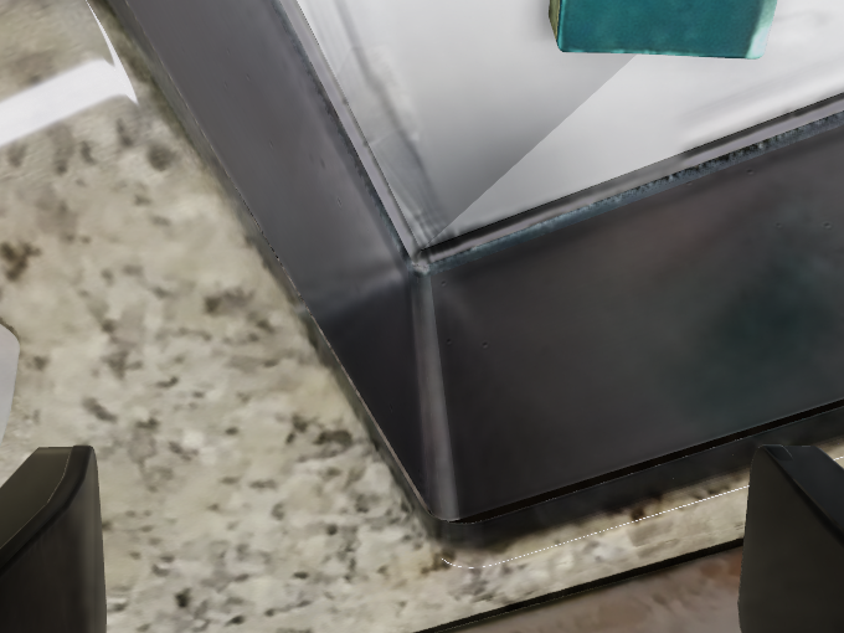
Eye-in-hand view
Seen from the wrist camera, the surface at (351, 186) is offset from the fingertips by 1.5 centimeters to the left.
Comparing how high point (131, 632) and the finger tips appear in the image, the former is lower.
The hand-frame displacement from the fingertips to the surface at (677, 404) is 8.7 centimeters to the right, 5.2 centimeters down and 19.0 centimeters forward.
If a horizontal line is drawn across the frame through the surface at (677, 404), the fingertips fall below it.
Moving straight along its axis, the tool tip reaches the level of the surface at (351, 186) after 25.7 centimeters.
